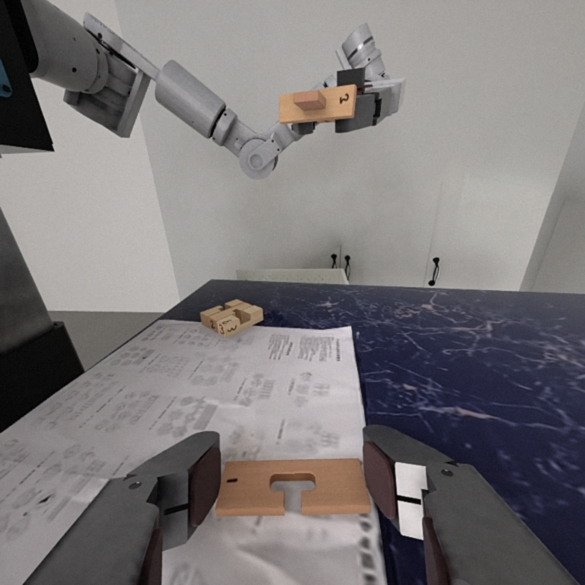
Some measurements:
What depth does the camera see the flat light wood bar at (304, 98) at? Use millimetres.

roughly 264 millimeters

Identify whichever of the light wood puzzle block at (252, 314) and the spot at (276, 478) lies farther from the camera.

the light wood puzzle block at (252, 314)

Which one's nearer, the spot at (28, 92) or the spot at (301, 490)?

the spot at (301, 490)

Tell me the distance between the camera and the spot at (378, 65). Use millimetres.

roughly 577 millimeters

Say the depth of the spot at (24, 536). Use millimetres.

roughly 144 millimeters

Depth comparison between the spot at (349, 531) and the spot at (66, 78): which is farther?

the spot at (66, 78)

